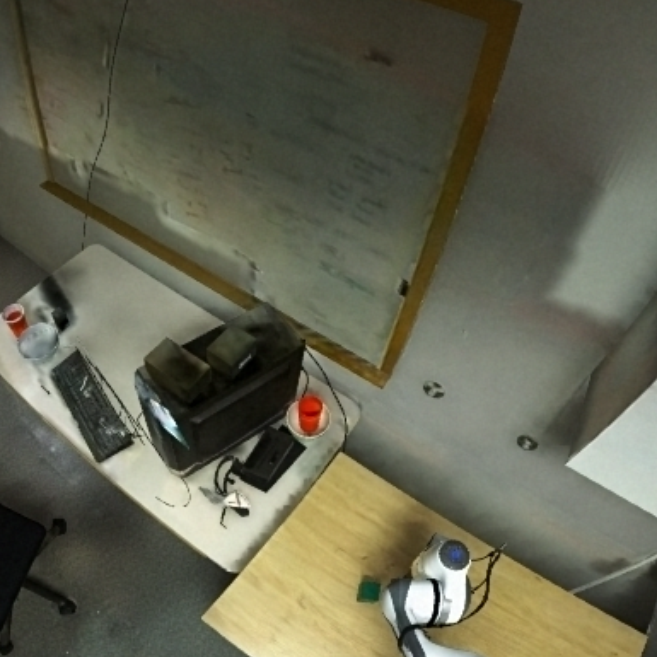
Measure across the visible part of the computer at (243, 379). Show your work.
Physical size ≈ 51.8 cm
Endpoints: (148, 429), (305, 348)
Size in pixels = √((305 − 148)² + (429 − 348)²) = 177 px
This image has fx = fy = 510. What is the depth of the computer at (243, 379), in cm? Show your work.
Depth = focal length × physical size ÷ size in pixels = 510 × 51.8 ÷ 177 = 149.3 cm
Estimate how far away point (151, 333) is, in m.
1.976
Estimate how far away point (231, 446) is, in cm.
163.6
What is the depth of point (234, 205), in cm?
161.0
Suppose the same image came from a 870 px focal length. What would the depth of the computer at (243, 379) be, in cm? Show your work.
Depth = focal length × physical size ÷ size in pixels = 870 × 51.8 ÷ 177 = 254.6 cm
